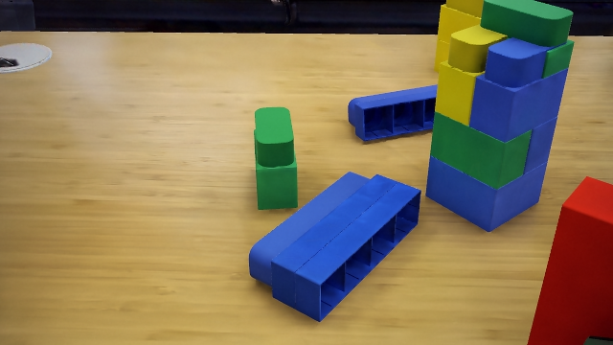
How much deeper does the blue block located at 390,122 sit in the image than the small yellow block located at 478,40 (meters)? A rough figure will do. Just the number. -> 0.16
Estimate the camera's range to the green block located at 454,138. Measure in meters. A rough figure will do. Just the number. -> 0.46
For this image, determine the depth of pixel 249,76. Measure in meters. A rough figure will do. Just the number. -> 0.72
